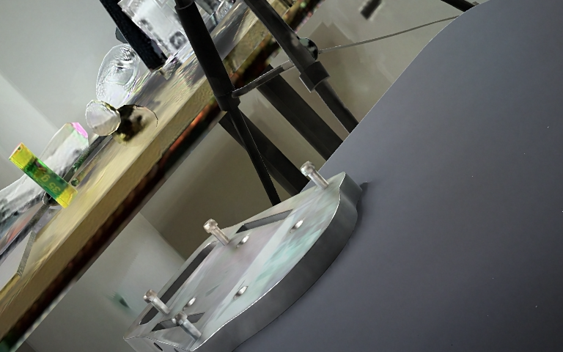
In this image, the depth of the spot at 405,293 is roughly one hundred twenty-four centimetres.
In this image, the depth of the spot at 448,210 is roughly one hundred thirty-one centimetres.
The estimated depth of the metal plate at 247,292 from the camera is one hundred forty-four centimetres.
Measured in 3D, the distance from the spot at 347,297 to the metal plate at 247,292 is fourteen centimetres.
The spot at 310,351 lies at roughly one hundred twenty-nine centimetres from the camera.
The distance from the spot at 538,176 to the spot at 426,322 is thirteen centimetres.
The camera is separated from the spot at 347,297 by one hundred thirty-two centimetres.
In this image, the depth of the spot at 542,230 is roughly one hundred fourteen centimetres.
